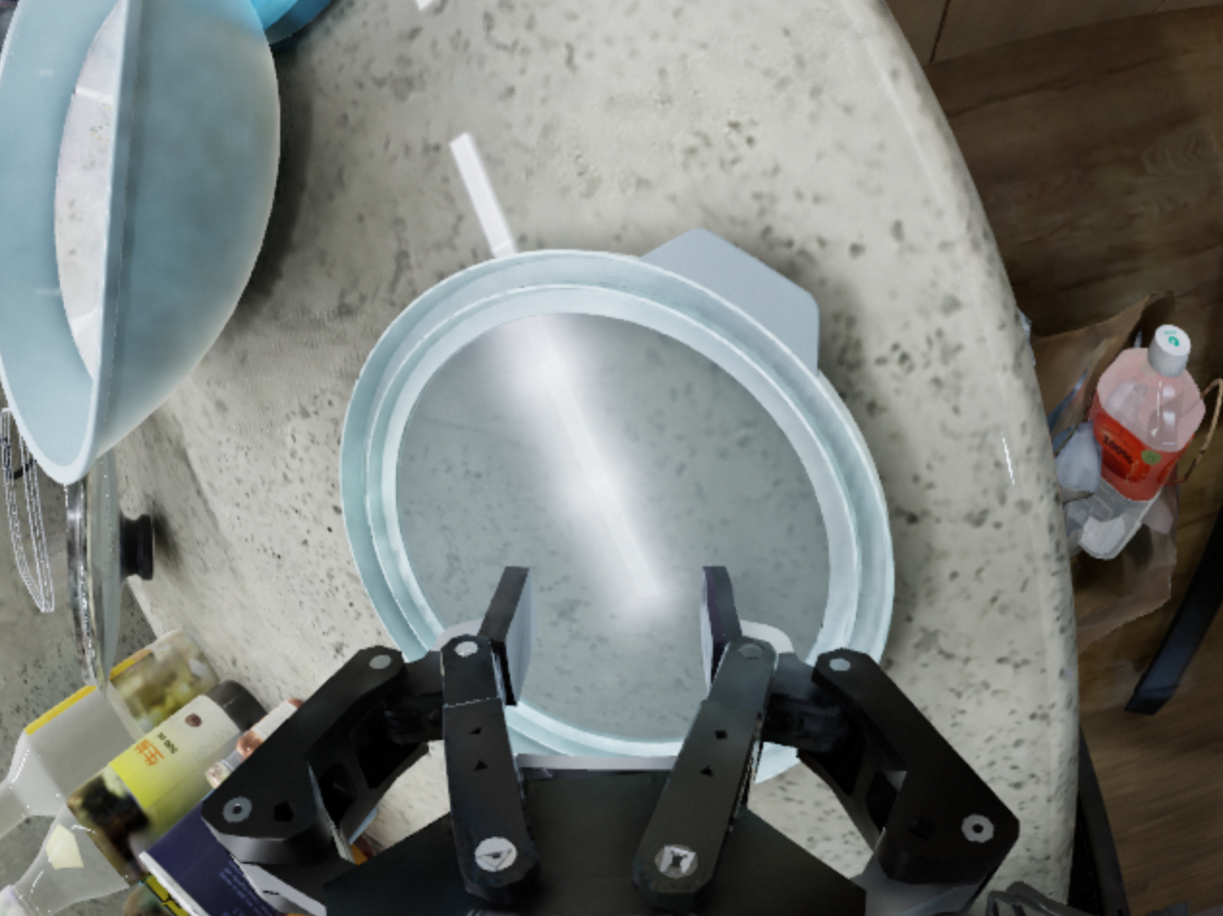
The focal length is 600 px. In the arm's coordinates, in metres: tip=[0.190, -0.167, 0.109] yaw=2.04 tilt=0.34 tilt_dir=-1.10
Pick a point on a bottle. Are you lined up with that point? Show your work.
Bottle: at (1135, 437)
Where the gripper would land: (633, 574)
Offset right in the image ≈ 0.294 m
Offset up in the image ≈ -0.003 m
Image right, in the arm's axes = (cos(yaw), sin(yaw)) = (cos(2.04), sin(2.04)) = (-0.452, 0.892)
Image up, in the arm's axes = (-sin(yaw), cos(yaw)) = (-0.892, -0.452)
Move = offset right × image right + offset up × image up = 0.294 × (-0.452, 0.892) + (-0.003) × (-0.892, -0.452) = (-0.130, 0.264) m
Goal = tip + move = (0.190, -0.167) + (-0.130, 0.264) = (0.060, 0.097) m
Distance to move = √((-0.130)² + 0.264²) = 0.294 m
Lined up (within 0.02 m)? 0.294 ≥ 0.02, so no
